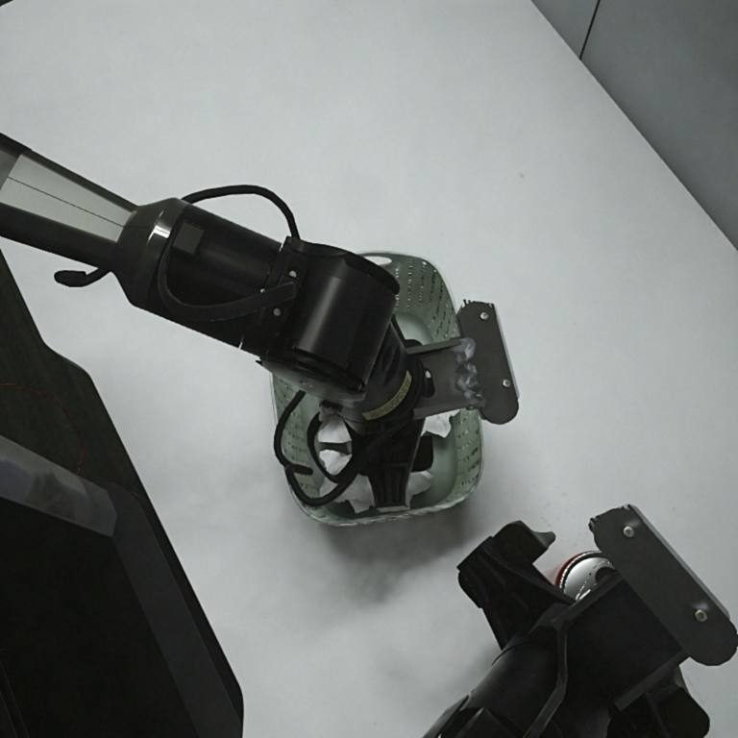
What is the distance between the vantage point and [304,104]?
32.23 inches

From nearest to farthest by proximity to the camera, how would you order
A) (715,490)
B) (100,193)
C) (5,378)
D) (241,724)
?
1. (100,193)
2. (715,490)
3. (241,724)
4. (5,378)

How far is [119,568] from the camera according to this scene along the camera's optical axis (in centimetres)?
119.1

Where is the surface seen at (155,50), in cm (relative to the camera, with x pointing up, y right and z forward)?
(33.7, -22.6, 84.8)

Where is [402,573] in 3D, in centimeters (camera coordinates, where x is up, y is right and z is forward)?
(-16.9, 2.7, 66.4)

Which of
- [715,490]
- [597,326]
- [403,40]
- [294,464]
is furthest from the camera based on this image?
[403,40]

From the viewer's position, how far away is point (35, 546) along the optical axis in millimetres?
916

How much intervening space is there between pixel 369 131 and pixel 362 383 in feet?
1.563

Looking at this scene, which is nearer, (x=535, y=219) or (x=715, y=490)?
(x=715, y=490)

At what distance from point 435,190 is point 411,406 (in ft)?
1.180

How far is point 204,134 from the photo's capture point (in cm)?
81.2

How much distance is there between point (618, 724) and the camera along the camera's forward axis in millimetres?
400

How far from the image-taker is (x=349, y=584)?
66.3cm

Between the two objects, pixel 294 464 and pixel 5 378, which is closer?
pixel 294 464

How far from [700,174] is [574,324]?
18.4 centimetres

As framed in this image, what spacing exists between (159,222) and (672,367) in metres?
0.506

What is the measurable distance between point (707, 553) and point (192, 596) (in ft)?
2.754

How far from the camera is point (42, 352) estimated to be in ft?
5.083

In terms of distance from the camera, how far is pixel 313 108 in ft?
2.679

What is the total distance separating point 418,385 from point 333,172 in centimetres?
37.4

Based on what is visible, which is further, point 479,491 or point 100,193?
point 479,491

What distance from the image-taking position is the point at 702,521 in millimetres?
668

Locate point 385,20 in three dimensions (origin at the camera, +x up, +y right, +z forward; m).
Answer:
(0.368, 0.018, 0.849)
